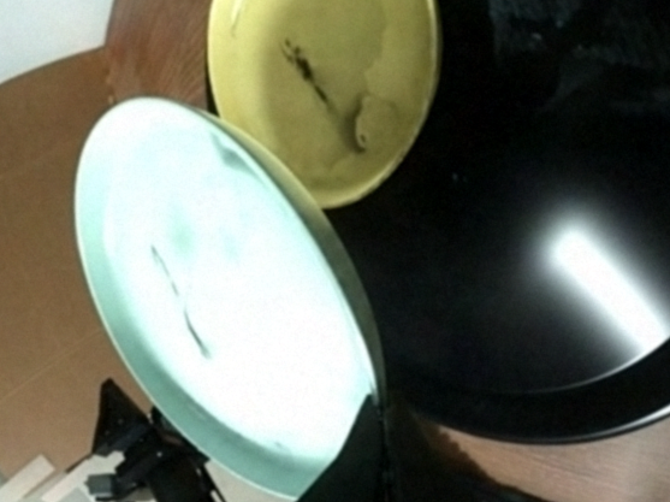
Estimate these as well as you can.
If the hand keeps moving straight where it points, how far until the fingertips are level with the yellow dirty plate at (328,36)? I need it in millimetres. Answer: Roughly 128 mm
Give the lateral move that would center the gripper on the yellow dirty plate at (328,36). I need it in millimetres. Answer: Left 27 mm
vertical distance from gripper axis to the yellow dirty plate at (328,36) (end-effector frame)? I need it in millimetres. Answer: Up 127 mm
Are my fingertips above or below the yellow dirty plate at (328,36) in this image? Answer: Below
